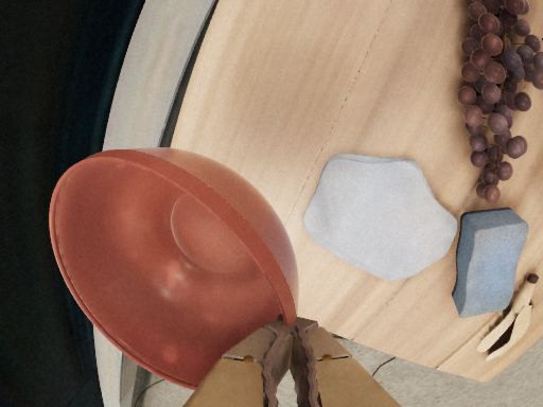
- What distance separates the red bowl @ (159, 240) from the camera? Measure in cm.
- Looks like 18.9 centimetres.
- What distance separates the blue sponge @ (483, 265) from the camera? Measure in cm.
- Looks like 21.2 centimetres.
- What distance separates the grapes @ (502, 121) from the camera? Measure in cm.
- Looks like 15.8 centimetres.
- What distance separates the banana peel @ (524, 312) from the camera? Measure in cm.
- Looks like 23.1 centimetres.
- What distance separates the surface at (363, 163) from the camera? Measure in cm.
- Looks like 24.1 centimetres.
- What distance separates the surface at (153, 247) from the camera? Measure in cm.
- Looks like 18.7 centimetres.
